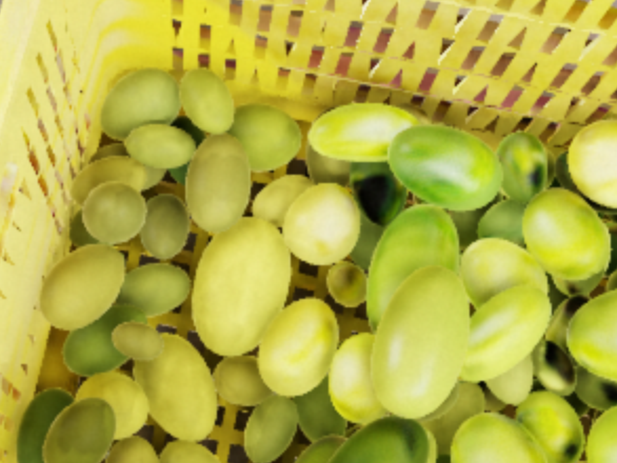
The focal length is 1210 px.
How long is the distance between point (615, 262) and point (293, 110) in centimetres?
20.5

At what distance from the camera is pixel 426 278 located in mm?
615

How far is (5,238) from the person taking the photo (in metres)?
0.523

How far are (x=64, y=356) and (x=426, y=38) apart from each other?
0.860ft

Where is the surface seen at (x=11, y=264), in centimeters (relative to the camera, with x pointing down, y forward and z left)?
(1.5, 55.3, 13.8)

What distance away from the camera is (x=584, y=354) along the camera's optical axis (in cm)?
63.2

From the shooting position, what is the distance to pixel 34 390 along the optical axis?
0.694 m

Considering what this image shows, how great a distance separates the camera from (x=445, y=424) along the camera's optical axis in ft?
2.176

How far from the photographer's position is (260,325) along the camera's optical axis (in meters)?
0.671

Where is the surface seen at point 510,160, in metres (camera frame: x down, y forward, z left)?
(-0.038, 0.674, -0.108)

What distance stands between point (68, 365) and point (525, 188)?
0.883 feet

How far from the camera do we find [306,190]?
69.8 centimetres

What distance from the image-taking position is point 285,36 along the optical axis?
0.643 meters

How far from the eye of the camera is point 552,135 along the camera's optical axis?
0.713m

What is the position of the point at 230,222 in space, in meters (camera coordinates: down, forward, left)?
(-0.005, 0.679, 0.044)
